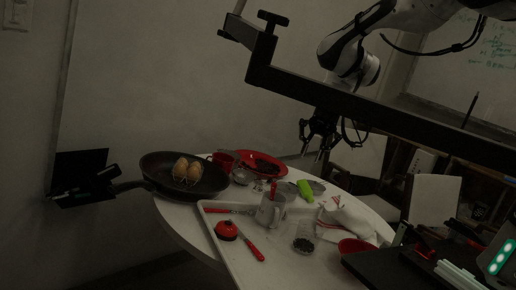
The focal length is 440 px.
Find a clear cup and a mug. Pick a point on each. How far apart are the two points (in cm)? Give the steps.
Clear cup: at (308, 227), depth ≈ 133.2 cm
Mug: at (273, 214), depth ≈ 135.6 cm
Offset in the image plane ≈ 11.2 cm
Depth offset = 135.6 - 133.2 = 2.4 cm
Straight-line distance = sqrt(offset in the image plane^2 + depth offset^2) = sqrt(11.2^2 + 2.4^2) = 11.5 cm
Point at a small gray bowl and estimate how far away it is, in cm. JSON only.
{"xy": [247, 177], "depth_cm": 167.7}
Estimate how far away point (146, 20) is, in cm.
150.4
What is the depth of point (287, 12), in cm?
207.1
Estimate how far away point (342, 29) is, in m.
1.131
